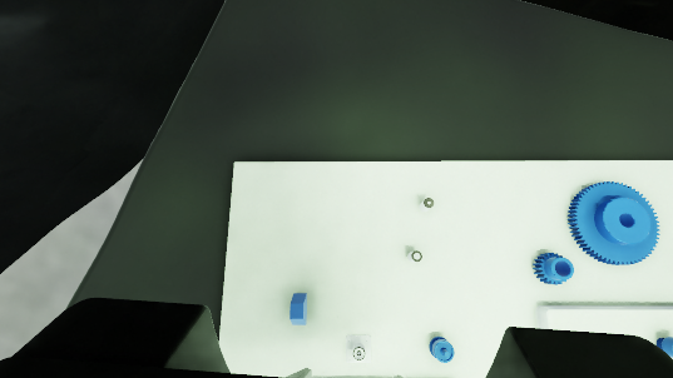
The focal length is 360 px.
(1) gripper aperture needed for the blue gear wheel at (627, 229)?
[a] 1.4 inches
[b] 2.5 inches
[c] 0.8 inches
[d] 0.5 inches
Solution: [b] 2.5 inches
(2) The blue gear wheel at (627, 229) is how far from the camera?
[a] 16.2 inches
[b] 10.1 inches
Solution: [b] 10.1 inches
